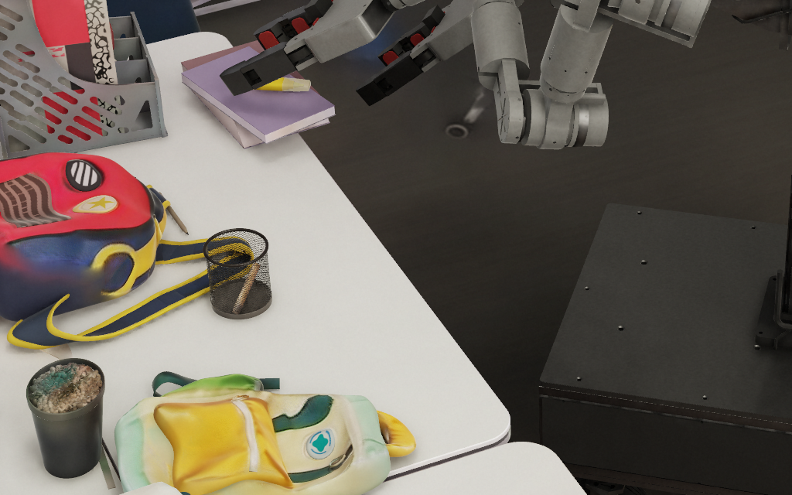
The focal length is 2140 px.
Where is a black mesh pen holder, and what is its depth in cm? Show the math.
Position in the image: (256, 296)
Opposite edges: (234, 228), (240, 319)
Span in the image = sqrt((240 - 234)^2 + (319 - 228)^2) = 91 px
Actual span: about 12.9 cm
Depth = focal length * actual span / span in the image = 2140 * 12.9 / 91 = 303.4 cm
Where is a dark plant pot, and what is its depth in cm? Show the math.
Position in the image: (79, 425)
Opposite edges: (65, 358), (65, 478)
Span in the image = 478 - 358 = 120 px
Actual span: about 15.5 cm
Depth = focal length * actual span / span in the image = 2140 * 15.5 / 120 = 276.4 cm
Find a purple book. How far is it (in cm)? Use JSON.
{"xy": [270, 118], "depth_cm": 330.5}
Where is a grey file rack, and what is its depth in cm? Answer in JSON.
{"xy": [150, 121], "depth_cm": 341.9}
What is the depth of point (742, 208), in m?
4.417
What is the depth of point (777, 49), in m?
4.940
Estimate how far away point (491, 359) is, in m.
4.044
